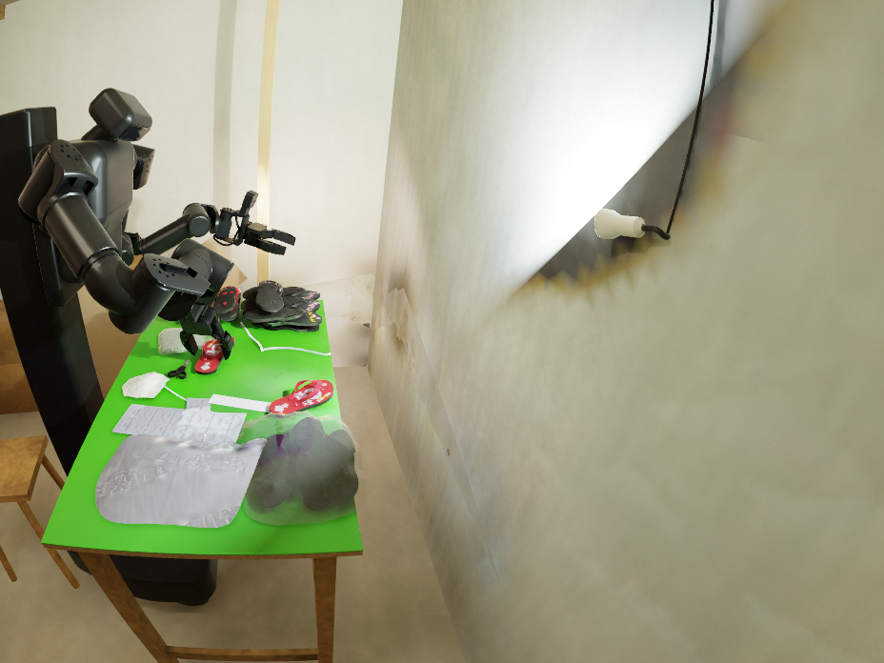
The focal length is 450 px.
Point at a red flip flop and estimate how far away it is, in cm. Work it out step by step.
Position in the image: (323, 389)
Opposite edges: (269, 406), (333, 386)
Apparent span = sqrt((333 - 269)^2 + (406 - 386)^2) = 67 px
Real span ≈ 16.4 cm
Depth = focal length * real span / apparent span = 450 * 16.4 / 67 = 110.1 cm
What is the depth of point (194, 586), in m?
1.206
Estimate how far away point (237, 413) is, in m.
0.972
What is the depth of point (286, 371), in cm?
115.4
